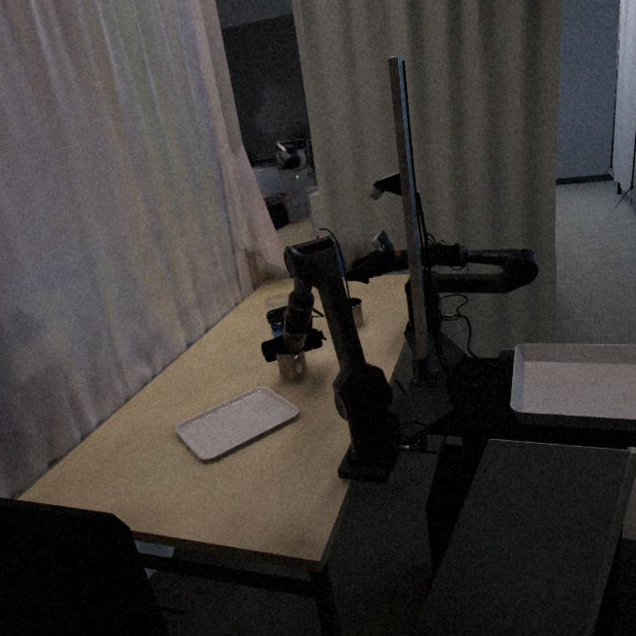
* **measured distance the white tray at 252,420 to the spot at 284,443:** 0.131 meters
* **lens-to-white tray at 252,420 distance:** 1.272 meters
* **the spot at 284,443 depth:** 1.175 meters
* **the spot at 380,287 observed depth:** 2.004 meters
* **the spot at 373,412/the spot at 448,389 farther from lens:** The spot at 448,389
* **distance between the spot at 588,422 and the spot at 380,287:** 1.068 meters
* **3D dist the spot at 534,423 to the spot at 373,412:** 0.345 meters
